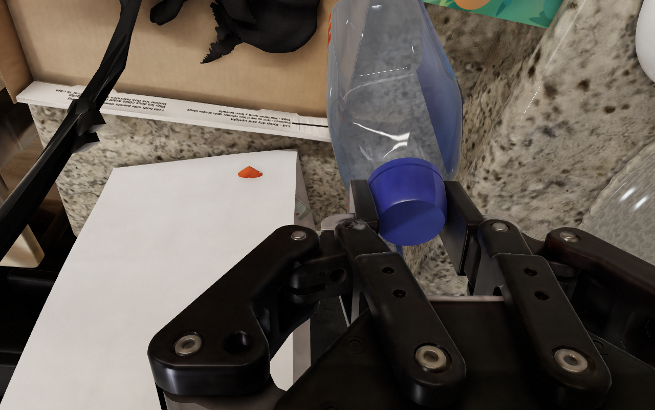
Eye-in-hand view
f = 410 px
I need the actual distance from the spot at (28, 16) to the woven placemat at (644, 155), not the on-screen one. Tell me briefly.
Around 56 centimetres, point to point.

Which is closer to the camera if you compare the spot at (505, 197) and the spot at (654, 5)? Tell me briefly.
It's the spot at (654, 5).

Along the viewing direction, how far away is the woven placemat at (644, 155)? Tell me briefly.
35 centimetres from the camera.

Which of the spot at (102, 34) and the spot at (172, 371) is at the greater distance from the camera? Tell me briefly.
The spot at (102, 34), I'd say.

I want to know how far the spot at (28, 16) is from the camera. Tell me briefly.
38 centimetres.

Camera distance of the spot at (19, 186)? Tell me briefly.
Maybe 8 centimetres.

Judging from the image, how far is the spot at (102, 34) from the spot at (19, 186)? Tell me briefly.
39 centimetres

